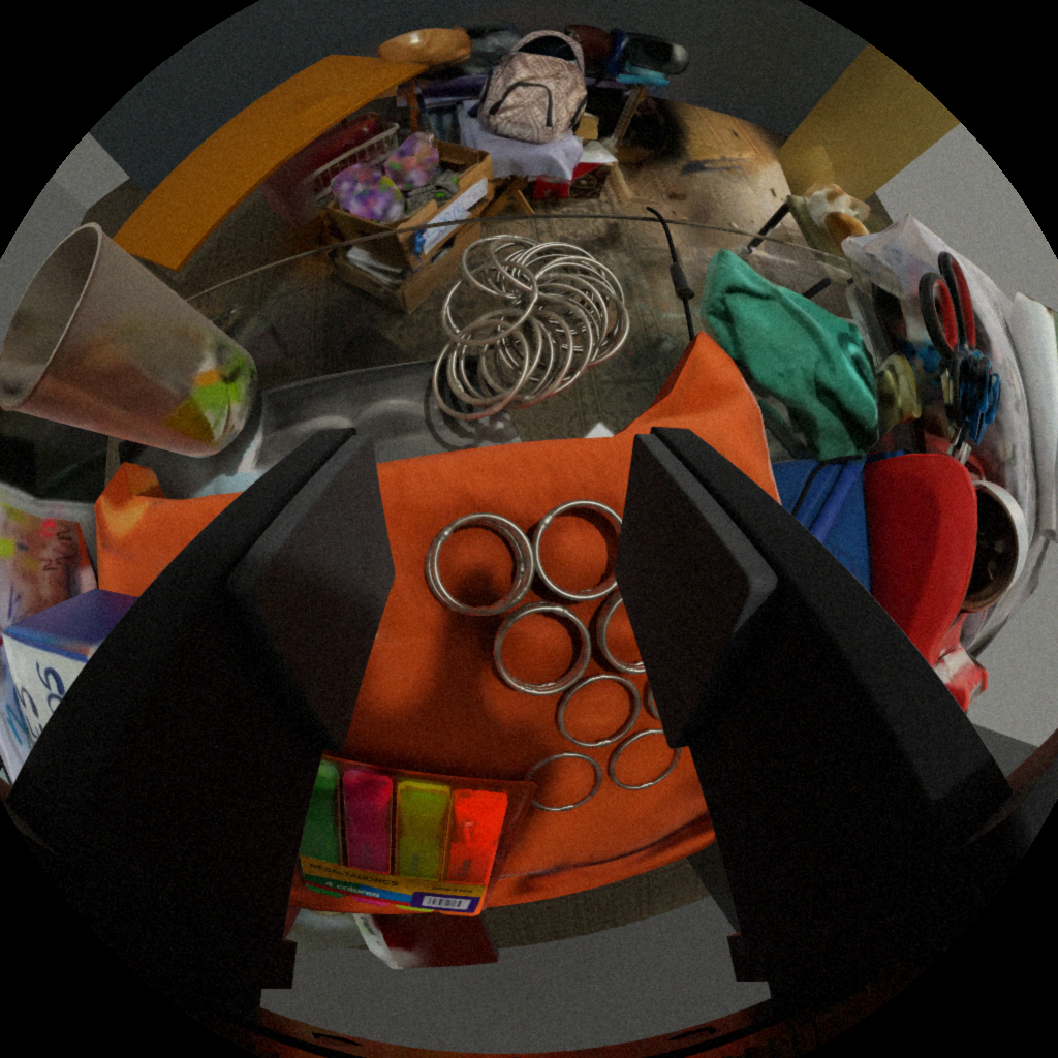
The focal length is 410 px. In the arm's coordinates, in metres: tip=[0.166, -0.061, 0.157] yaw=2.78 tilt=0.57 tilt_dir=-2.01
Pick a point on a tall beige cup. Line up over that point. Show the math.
Tall beige cup: at (194, 396)
Where the gripper would land: (495, 521)
Gap right in the image ≈ -0.139 m
Gap up in the image ≈ 0.059 m
Image right, in the arm's axes = (cos(yaw), sin(yaw)) = (cos(2.78), sin(2.78)) = (-0.935, 0.354)
Image up, in the arm's axes = (-sin(yaw), cos(yaw)) = (-0.354, -0.935)
Move = gap right × image right + gap up × image up = -0.139 × (-0.935, 0.354) + 0.059 × (-0.354, -0.935) = (0.109, -0.104) m
Target = tip + move = (0.166, -0.061) + (0.109, -0.104) = (0.275, -0.165) m
Length of the move = √(0.109² + (-0.104)²) = 0.151 m
Lined up to begin with (within 0.02 m)? 0.151 ≥ 0.02, so no
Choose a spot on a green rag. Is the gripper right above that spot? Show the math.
Green rag: at (827, 382)
Where the gripper would land: (495, 521)
Gap right in the image ≈ 0.195 m
Gap up in the image ≈ 0.084 m
Image right, in the arm's axes = (cos(yaw), sin(yaw)) = (cos(2.78), sin(2.78)) = (-0.935, 0.354)
Image up, in the arm's axes = (-sin(yaw), cos(yaw)) = (-0.354, -0.935)
Move = gap right × image right + gap up × image up = 0.195 × (-0.935, 0.354) + 0.084 × (-0.354, -0.935) = (-0.212, -0.010) m
Target = tip + move = (0.166, -0.061) + (-0.212, -0.010) = (-0.046, -0.071) m
Length of the move = √((-0.212)² + (-0.010)²) = 0.212 m
Lined up (within 0.02 m)? 0.212 ≥ 0.02, so no
